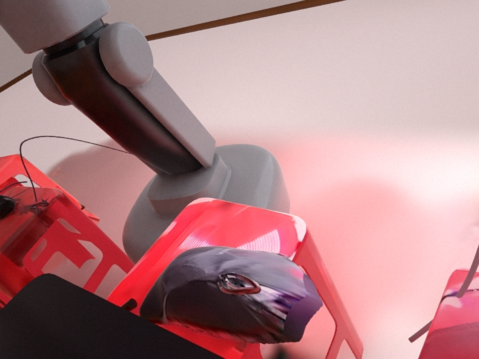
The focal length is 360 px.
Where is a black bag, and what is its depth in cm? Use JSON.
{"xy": [255, 303], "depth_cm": 49.2}
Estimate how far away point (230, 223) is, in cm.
71.0
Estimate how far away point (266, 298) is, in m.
0.49
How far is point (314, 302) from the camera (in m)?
0.51
